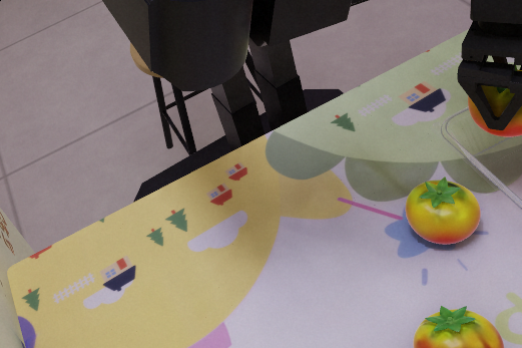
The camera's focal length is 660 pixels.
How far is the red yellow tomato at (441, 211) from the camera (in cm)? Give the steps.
Physical span ≈ 7.5 cm
Edges: (408, 194), (475, 229)
Apparent span = √((475 − 408)² + (229 − 194)²) = 76 px
Depth = focal length × physical span ÷ apparent span = 660 × 7.5 ÷ 76 = 65.1 cm
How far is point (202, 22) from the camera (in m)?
0.449
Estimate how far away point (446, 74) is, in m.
0.888
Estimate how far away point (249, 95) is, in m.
1.158
